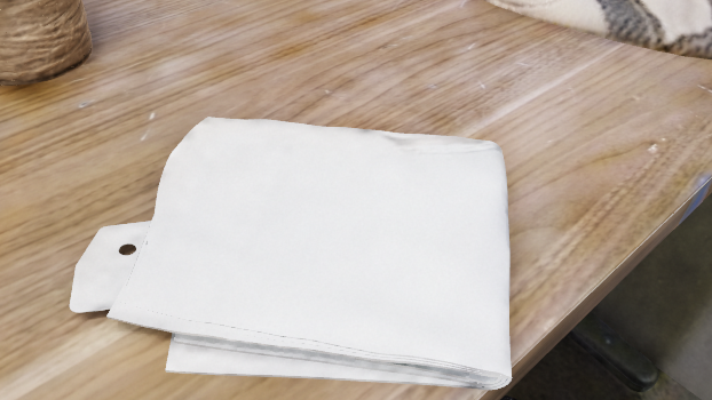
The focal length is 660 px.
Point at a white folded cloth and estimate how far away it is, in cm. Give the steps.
Position in the image: (353, 286)
Edges: (92, 239), (509, 261)
Span in the image = sqrt((509 - 92)**2 + (261 - 239)**2) = 418 px
Physical span ~ 17.3 cm
Depth = focal length * physical span / span in the image = 660 * 17.3 / 418 = 27.3 cm
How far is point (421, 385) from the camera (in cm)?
24.8
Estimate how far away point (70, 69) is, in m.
0.362
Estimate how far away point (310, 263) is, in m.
0.269
